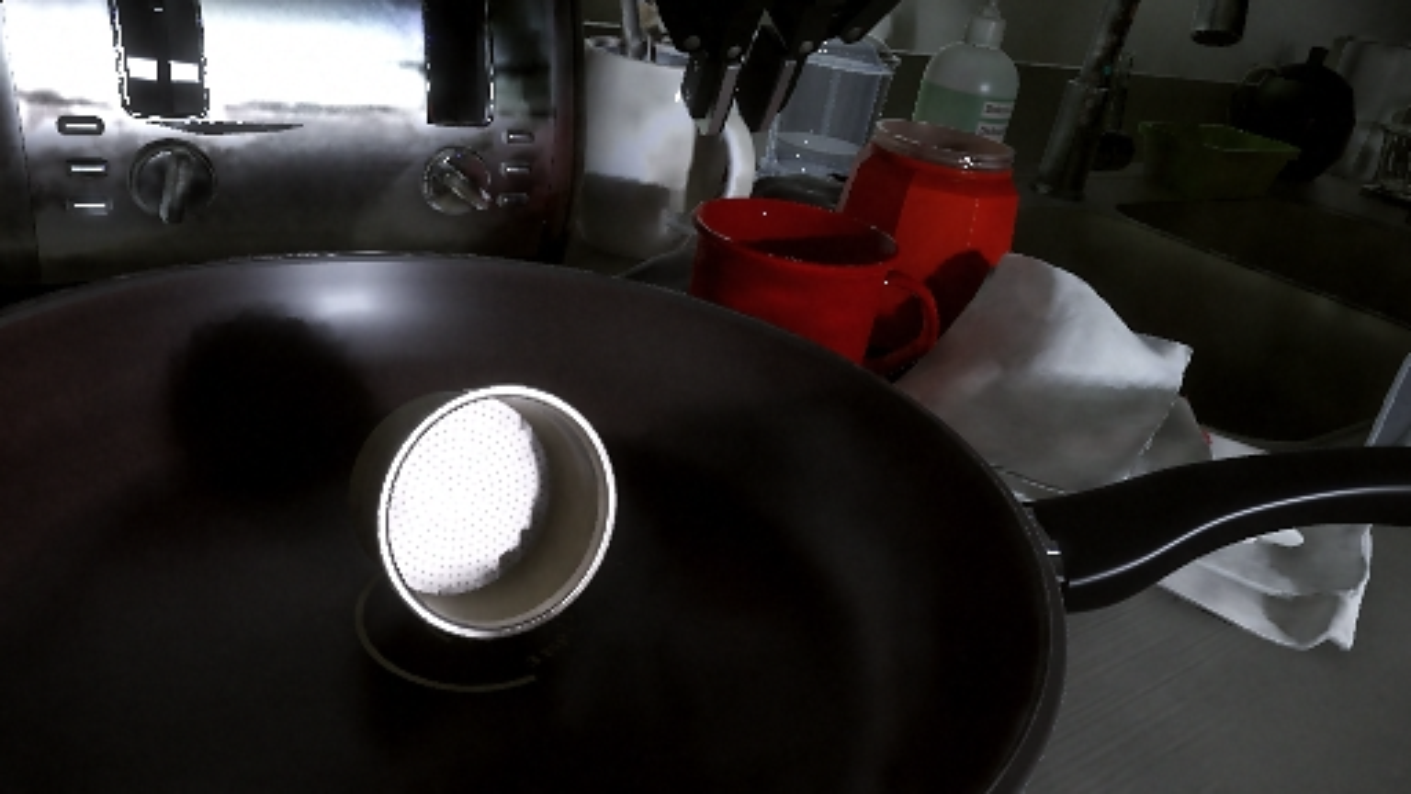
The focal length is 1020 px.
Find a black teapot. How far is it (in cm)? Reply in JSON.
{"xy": [1313, 119], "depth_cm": 126.8}
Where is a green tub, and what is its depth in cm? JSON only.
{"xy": [1197, 155], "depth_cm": 107.0}
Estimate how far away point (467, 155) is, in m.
0.470
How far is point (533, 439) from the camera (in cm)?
30.9
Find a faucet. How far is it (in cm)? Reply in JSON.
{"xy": [1087, 117], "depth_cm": 94.6}
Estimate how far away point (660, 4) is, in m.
0.330
